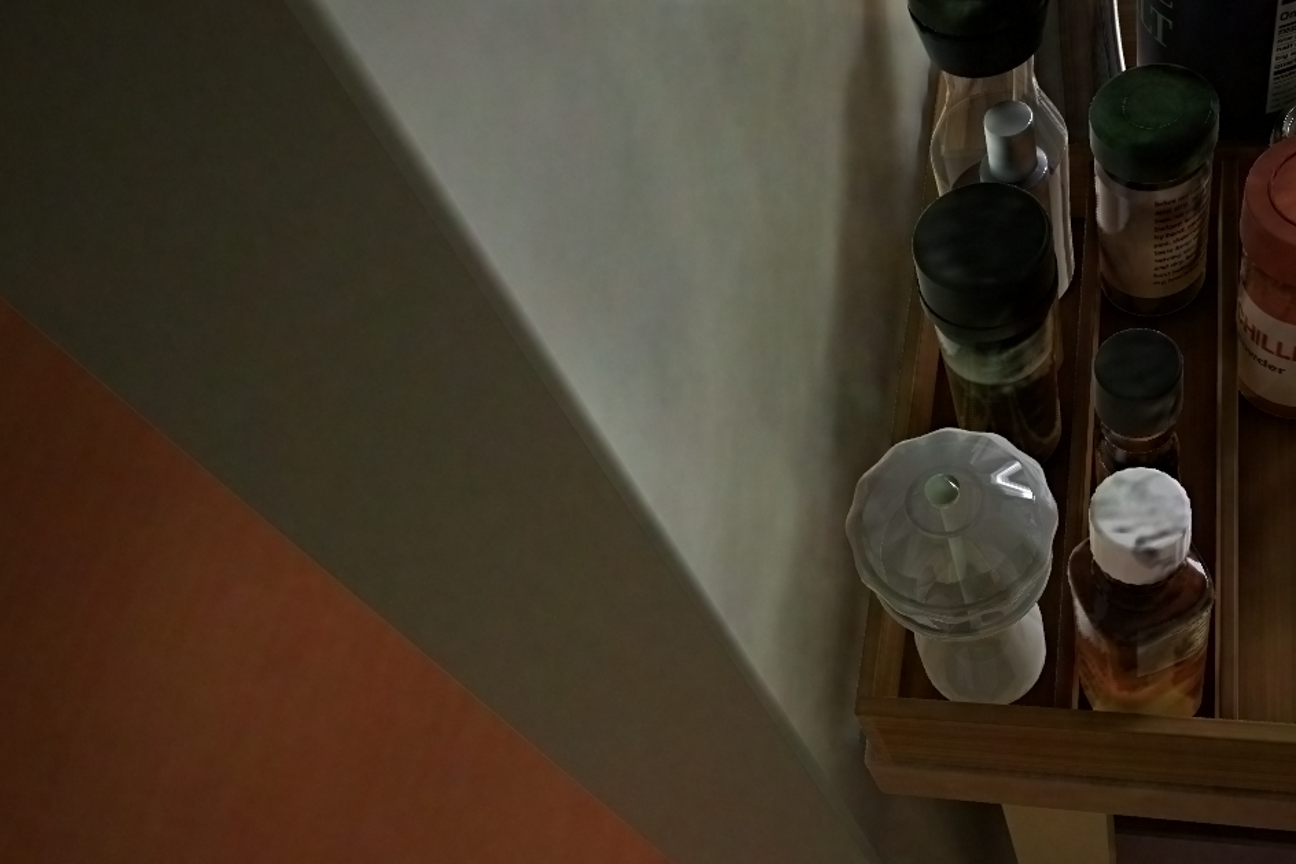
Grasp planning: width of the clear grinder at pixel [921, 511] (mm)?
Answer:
66 millimeters
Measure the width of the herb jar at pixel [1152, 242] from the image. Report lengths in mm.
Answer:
44 millimeters
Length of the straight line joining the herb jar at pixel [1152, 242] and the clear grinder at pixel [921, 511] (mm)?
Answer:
191 millimeters
